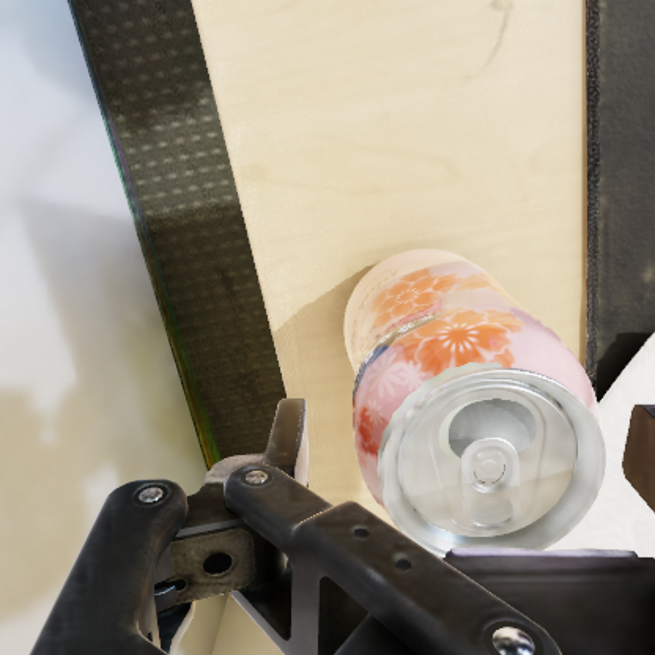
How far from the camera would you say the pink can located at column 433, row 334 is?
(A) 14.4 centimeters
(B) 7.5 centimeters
(A) 14.4 centimeters
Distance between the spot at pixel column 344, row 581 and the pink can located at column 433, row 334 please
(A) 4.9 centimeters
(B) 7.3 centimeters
(B) 7.3 centimeters
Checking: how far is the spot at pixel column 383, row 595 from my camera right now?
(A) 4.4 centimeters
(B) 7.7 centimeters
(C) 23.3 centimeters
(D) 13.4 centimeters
(B) 7.7 centimeters
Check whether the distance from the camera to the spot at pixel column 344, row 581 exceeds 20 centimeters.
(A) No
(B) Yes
(A) No
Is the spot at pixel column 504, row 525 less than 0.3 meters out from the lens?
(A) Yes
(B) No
(A) Yes
